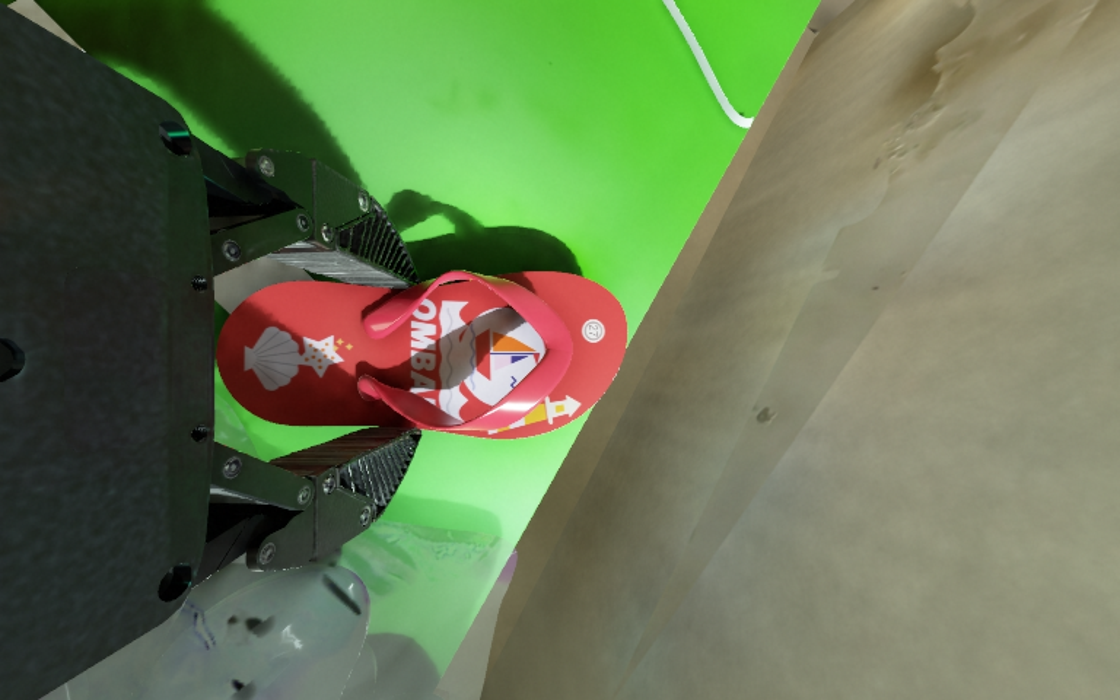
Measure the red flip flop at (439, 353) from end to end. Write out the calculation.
Physical size ~ 17.2 cm
Opposite edges: (215, 350), (624, 356)
Size in the image = sqrt((624 - 215)**2 + (356 - 350)**2) = 409 px
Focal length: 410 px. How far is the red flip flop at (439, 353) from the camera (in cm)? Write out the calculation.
Distance = focal length * physical size / size in the image = 410 * 17.2 / 409 = 17.2 cm
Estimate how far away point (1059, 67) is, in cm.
54.6
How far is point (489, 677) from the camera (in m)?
1.048
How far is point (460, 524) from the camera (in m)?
0.212
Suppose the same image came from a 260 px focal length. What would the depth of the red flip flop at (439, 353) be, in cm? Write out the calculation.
Distance = focal length * physical size / size in the image = 260 * 17.2 / 409 = 10.9 cm
